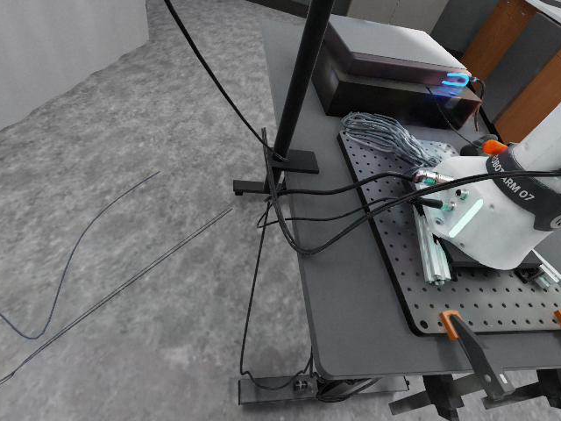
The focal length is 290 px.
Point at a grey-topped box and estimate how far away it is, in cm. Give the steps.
Position in the image: (365, 42)
Opposite edges: (326, 41), (466, 67)
Size in the image = √((466 - 326)² + (67 - 41)²) = 142 px
Physical size ≈ 37.1 cm
Distance from the camera = focal length × physical size / size in the image = 290 × 37.1 / 142 = 75.8 cm
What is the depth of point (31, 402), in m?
0.884
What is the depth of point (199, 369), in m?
1.026
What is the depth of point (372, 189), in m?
0.564
